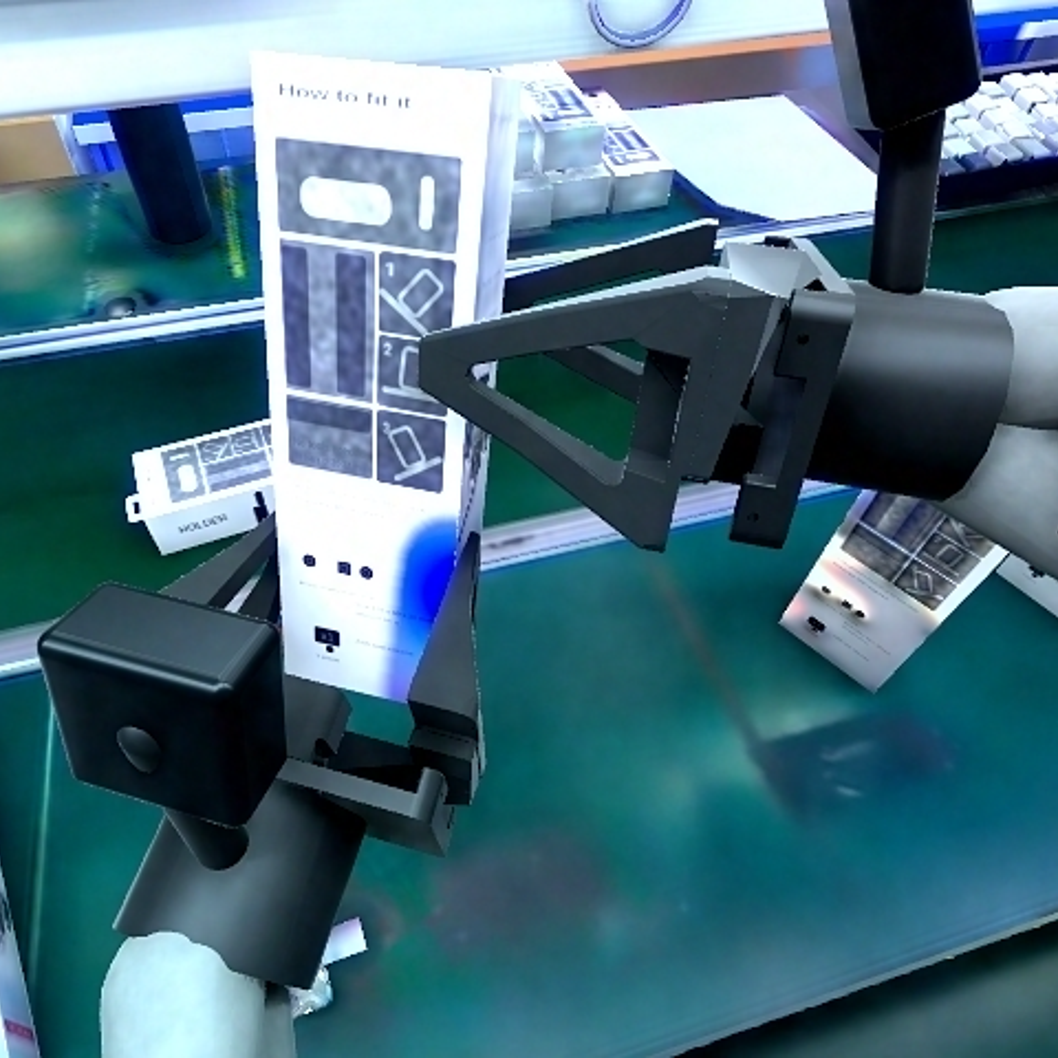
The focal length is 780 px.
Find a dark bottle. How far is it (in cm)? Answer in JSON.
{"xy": [168, 162], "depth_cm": 71.8}
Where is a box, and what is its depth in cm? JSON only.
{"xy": [631, 190], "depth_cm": 81.2}
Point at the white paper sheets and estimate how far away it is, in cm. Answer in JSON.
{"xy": [776, 146], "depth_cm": 91.8}
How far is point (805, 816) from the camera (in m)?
0.44
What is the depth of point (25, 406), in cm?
64.3
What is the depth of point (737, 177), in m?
0.87
